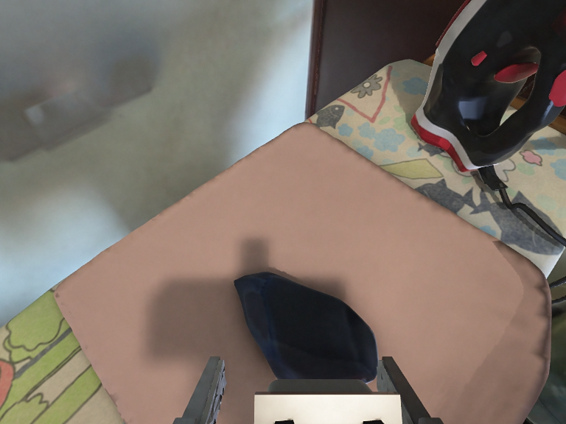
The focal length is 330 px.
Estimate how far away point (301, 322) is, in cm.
27.3
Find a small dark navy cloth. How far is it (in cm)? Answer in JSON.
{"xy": [307, 343], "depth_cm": 26.5}
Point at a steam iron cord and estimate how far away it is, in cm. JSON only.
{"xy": [542, 222], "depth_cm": 34.0}
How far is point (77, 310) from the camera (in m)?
0.313
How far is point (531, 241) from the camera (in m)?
0.353
